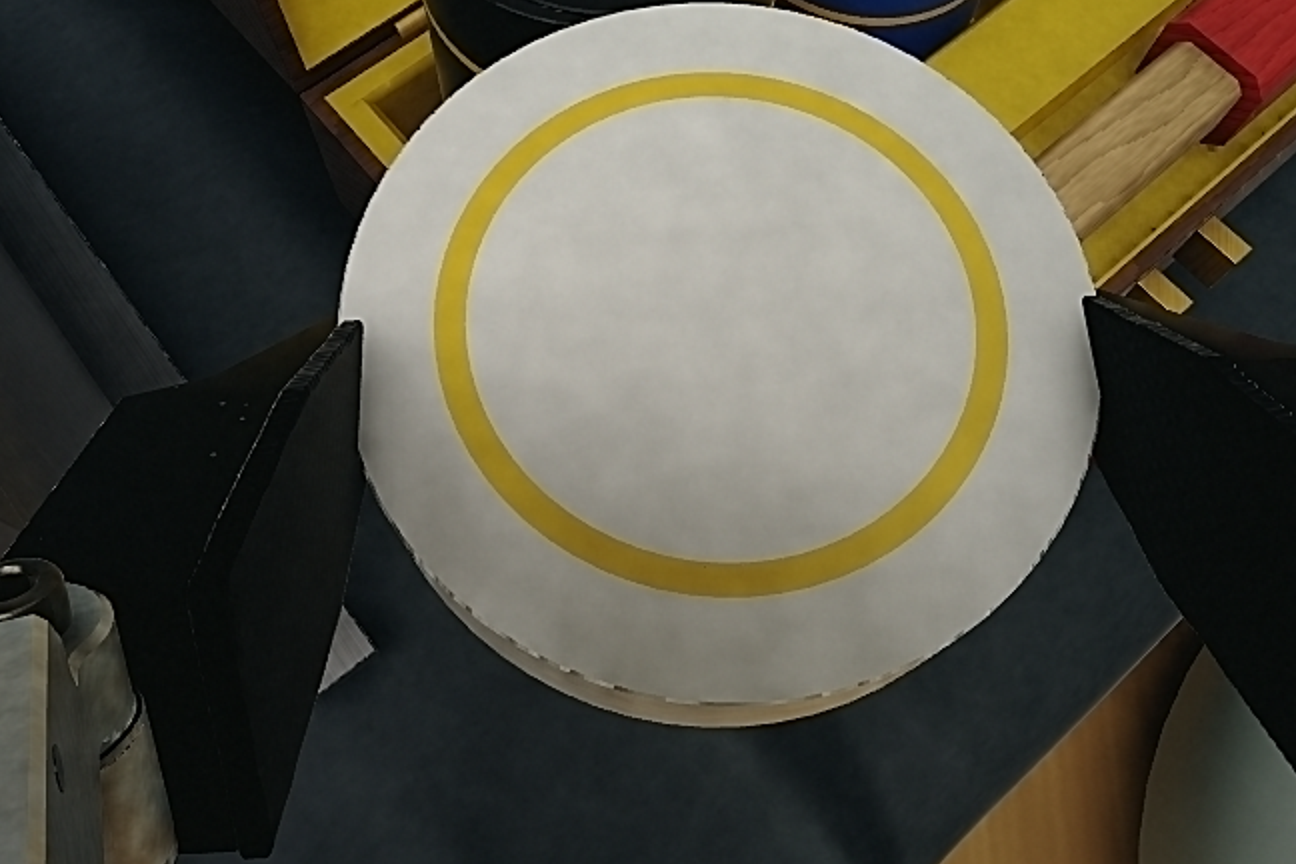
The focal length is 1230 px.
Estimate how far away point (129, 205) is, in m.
0.314
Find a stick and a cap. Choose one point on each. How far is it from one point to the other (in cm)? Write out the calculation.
Stick: pixel (1289, 17), depth ≈ 26.3 cm
Cap: pixel (701, 363), depth ≈ 11.4 cm
Gap across the image ≈ 15.2 cm
Depth gap = 26.3 − 11.4 = 14.9 cm
Distance = √(gap across the image² + depth gap²) = √(15.2² + 14.9²) = 21.3 cm
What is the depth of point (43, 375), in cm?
22.4
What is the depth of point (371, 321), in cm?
11.5
